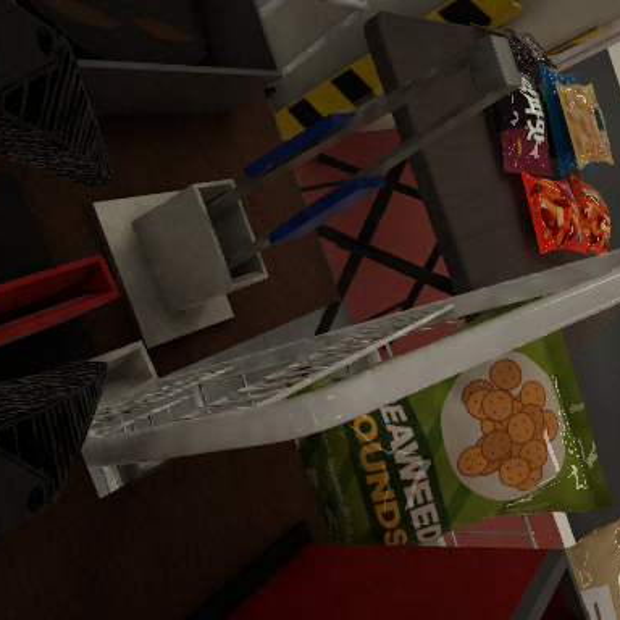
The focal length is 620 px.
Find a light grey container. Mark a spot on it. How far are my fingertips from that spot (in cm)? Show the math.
Where the fingertips would meet: pixel (105, 274), depth ≈ 20.1 cm
Light grey container: pixel (160, 262), depth ≈ 36.7 cm
Ahead = object depth - fingertip depth = 36.7 - 20.1 = 16.6 cm
Right of the fingertips ≈ -3.1 cm
Down from the fingertips ≈ -1.7 cm
Straight-line distance = √(ahead² + right² + down²) = √(16.6² + (-3.1)² + (-1.7)²) = 17.0 cm
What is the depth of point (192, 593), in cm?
35.5
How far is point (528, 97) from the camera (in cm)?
126.6
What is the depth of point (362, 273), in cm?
203.0
